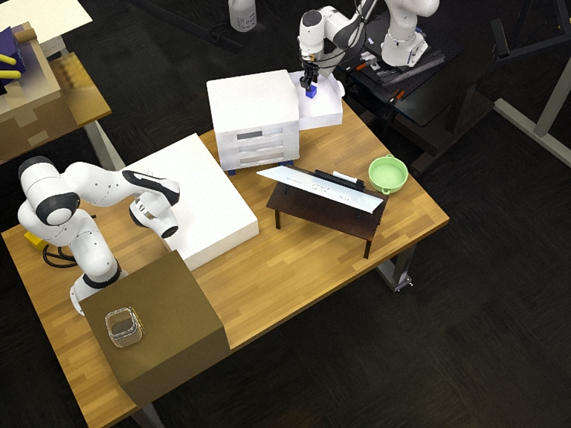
Let's figure out how wide the light green bowl at x=392, y=171 is. Give it in cm. Answer in a sentence.
Answer:
It measures about 16 cm.
How far apart are the clear plastic jar at x=120, y=328 and the light green bowl at x=392, y=171 in real space, point to point (cm)? Tell me briefly.
Answer:
About 125 cm apart.
Compared to 19 cm, is the clear plastic jar at x=120, y=328 wider? True or false?
Answer:
false
Compute the depth of the clear plastic jar at x=120, y=328 in camera coordinates. Give it in cm. Answer in a sentence.
Answer:
It's 199 cm away.
Please report the distance between the lens and the whiteboard at x=294, y=176. Give it in cm. Tell me briefly.
Answer:
Maybe 222 cm.
What's the camera's distance to the light green bowl at x=392, y=171 (cm)? Answer in a sentence.
Answer:
It's roughly 257 cm from the lens.
